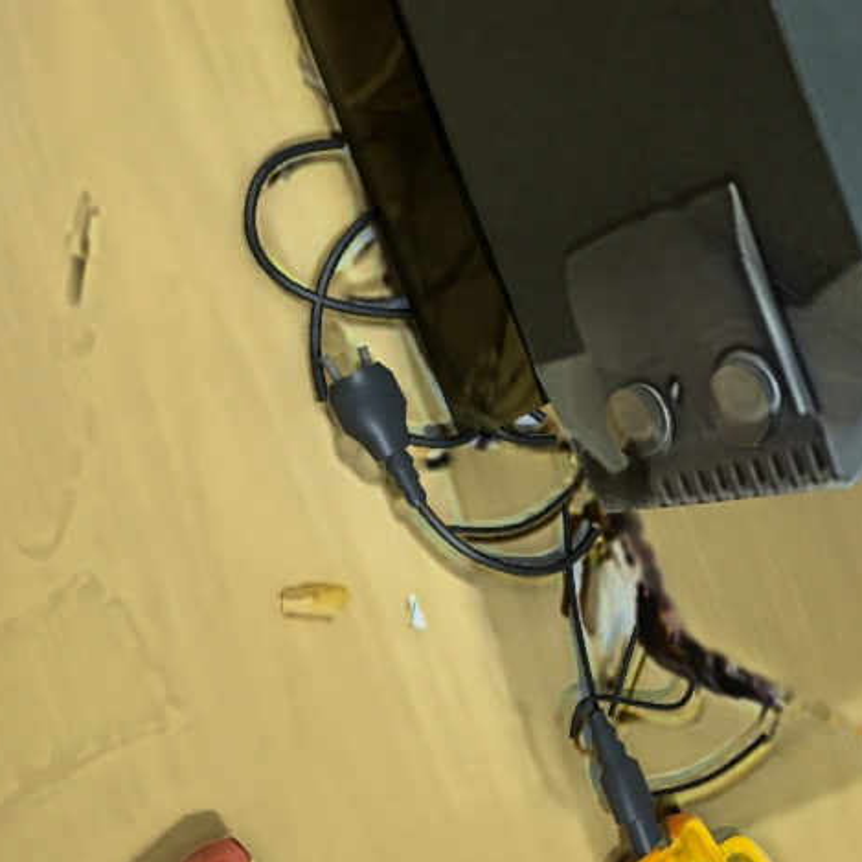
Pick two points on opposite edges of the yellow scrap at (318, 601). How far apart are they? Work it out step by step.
Physical span ≈ 2.1 cm
Edge pixels: (281, 601), (340, 601)
Span in pixels = 340 − 281 = 59 px
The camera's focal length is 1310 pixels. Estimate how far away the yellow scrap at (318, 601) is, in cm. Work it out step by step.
Depth = focal length × physical span ÷ span in pixels = 1310 × 2.1 ÷ 59 = 46.6 cm
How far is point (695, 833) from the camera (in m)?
0.53
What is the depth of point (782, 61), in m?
0.34
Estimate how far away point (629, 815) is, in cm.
51.1
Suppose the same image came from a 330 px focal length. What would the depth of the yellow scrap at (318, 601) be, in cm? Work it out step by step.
Depth = focal length × physical span ÷ span in pixels = 330 × 2.1 ÷ 59 = 11.7 cm
